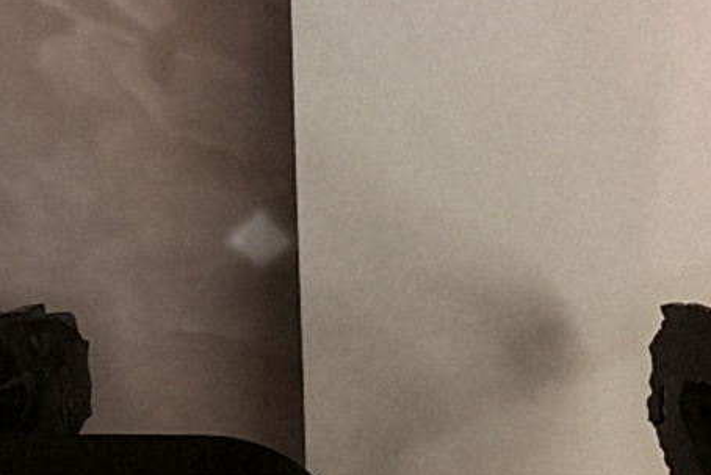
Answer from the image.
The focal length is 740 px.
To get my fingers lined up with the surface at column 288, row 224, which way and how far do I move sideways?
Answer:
Looks like 1.7 cm left.
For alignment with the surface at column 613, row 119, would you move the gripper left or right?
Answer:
The surface at column 613, row 119? right.
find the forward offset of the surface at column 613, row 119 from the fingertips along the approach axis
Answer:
I'd say 2.2 cm.
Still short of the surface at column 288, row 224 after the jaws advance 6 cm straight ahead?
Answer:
no
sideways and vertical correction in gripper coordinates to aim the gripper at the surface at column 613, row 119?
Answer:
It's 4.2 cm right and 3.4 cm up in the gripper's frame.
